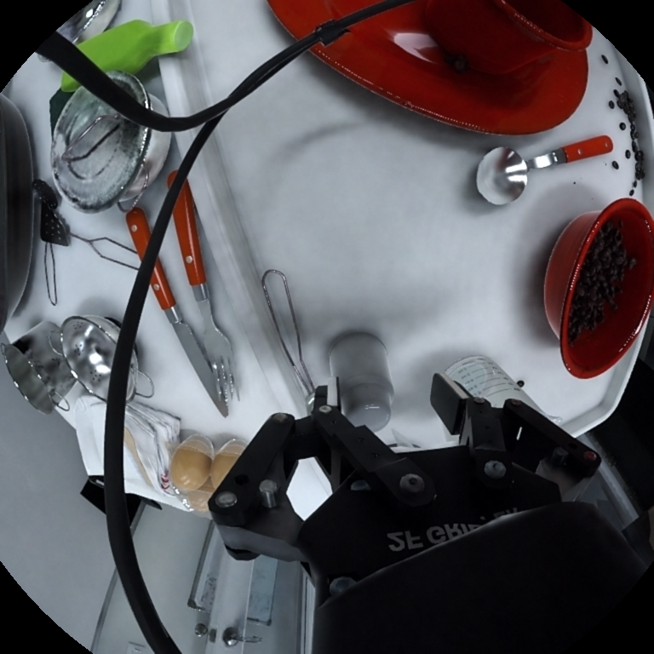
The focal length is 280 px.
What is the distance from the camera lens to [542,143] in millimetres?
136

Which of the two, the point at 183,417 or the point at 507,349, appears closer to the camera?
the point at 507,349

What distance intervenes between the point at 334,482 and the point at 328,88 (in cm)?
21.5

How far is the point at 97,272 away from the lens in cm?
18.8

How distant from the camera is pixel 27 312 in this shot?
20.3 cm

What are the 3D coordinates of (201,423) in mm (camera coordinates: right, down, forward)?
(-136, 105, 267)

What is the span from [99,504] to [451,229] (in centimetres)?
101.4

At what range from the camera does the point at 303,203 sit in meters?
0.167

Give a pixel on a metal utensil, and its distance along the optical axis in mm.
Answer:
(216, 341), 215 mm

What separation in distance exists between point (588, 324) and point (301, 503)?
426 mm

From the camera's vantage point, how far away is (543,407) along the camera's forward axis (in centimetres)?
26.0

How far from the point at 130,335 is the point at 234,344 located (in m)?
0.167

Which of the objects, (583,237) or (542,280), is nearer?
(583,237)

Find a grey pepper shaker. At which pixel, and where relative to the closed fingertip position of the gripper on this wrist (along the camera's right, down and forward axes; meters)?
[359,371], offset (-0.016, -0.010, 0.005)

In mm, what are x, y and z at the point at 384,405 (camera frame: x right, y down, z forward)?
(33, 45, 153)

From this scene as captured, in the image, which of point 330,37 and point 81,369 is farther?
point 81,369

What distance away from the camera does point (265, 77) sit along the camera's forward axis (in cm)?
8.0

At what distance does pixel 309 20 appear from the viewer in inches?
3.64

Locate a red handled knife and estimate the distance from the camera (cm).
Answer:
(157, 278), 18.3 cm

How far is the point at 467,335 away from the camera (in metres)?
0.212
